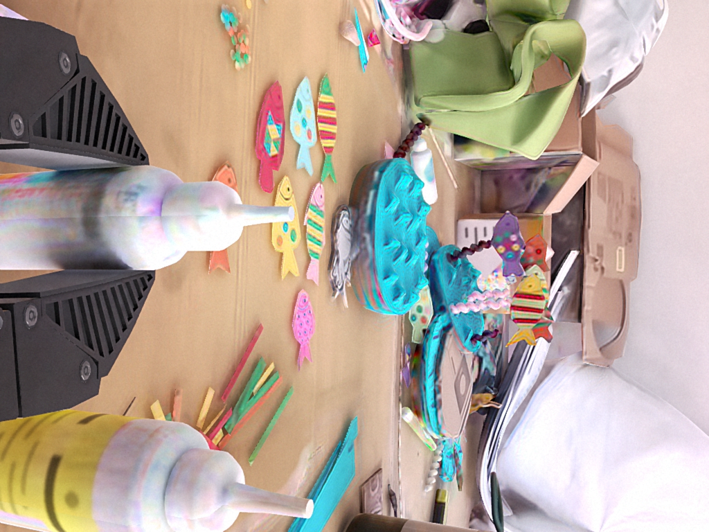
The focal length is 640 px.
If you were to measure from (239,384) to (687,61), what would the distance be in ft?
3.773

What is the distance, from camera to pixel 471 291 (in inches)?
32.75

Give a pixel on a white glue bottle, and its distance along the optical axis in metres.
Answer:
(60, 201), 0.182 metres

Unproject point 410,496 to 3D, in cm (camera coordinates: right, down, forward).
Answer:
(6.4, 26.3, 72.9)

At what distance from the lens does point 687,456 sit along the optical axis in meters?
1.047

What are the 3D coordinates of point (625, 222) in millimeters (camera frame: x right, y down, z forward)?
(474, -76, 1116)

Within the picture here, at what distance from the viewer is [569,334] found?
1229 millimetres

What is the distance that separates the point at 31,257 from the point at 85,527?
8.2 cm

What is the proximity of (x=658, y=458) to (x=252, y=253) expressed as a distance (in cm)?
90.8

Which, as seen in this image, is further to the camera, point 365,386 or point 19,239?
point 365,386

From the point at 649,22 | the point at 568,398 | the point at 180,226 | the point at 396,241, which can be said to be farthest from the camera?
the point at 568,398

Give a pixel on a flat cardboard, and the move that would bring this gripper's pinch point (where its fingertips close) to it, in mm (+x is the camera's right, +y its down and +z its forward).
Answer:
(611,326), offset (517, 118, 889)

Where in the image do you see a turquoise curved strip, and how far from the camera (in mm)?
[427, 355], 693 mm

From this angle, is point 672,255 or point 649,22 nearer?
point 649,22

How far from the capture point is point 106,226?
177 millimetres

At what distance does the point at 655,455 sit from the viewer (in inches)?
41.02

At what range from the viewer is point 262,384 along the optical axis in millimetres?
414

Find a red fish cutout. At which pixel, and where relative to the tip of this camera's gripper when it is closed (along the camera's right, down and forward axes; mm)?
[270,161], offset (23, -53, 213)

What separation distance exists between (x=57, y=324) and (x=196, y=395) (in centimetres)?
20.9

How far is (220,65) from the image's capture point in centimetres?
36.7

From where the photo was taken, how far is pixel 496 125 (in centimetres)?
69.0
